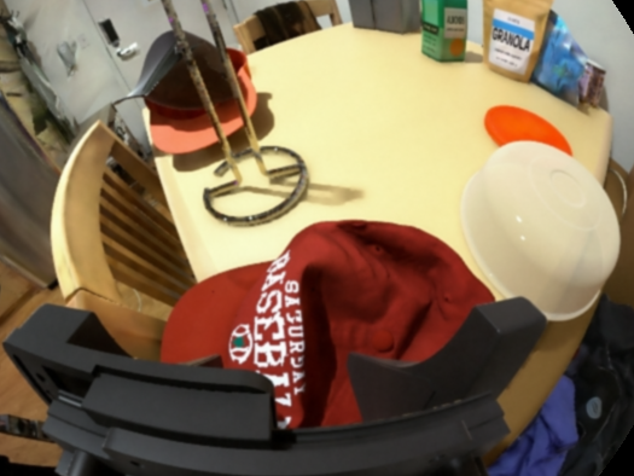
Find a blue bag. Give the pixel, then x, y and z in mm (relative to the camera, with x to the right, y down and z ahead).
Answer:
(550, 63), at (497, -348, 332)

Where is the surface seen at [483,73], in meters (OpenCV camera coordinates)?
(0.372, -0.348, 0.438)

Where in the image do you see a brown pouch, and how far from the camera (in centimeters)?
[510, 13], 31.7 centimeters

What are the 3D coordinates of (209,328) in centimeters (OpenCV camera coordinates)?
(-8.3, 7.2, 19.4)

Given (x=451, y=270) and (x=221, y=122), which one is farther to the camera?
(x=221, y=122)

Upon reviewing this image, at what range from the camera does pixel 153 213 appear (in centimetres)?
46.8

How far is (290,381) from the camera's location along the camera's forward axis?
5.37 inches

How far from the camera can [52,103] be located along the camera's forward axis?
887 mm

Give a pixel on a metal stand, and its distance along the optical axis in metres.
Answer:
(224, 219), 0.285 metres

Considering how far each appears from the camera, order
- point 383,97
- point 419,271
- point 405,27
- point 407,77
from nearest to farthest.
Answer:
point 419,271 → point 383,97 → point 407,77 → point 405,27

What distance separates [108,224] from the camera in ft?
0.97

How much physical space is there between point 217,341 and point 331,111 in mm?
359

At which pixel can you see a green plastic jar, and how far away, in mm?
[438,32], 416 mm

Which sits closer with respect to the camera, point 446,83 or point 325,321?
point 325,321

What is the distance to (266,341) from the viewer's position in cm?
14.7

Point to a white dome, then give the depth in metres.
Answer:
[541, 232], 0.164 metres

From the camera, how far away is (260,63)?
23.55 inches

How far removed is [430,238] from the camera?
173 millimetres

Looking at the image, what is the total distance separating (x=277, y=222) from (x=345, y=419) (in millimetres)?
199

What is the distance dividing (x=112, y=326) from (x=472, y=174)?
38.9 centimetres

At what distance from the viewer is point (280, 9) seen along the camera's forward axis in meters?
0.70

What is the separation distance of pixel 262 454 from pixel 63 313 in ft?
0.17
